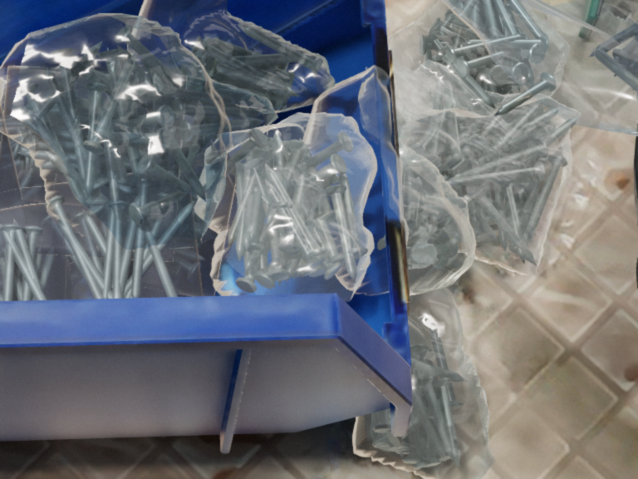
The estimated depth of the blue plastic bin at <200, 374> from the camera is 674 millimetres.
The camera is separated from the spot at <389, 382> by 657 millimetres.
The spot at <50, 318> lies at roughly 605 millimetres from the camera.
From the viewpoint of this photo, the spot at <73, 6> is 733 millimetres away.
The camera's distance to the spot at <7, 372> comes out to 660 millimetres.
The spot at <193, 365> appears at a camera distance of 665 millimetres.
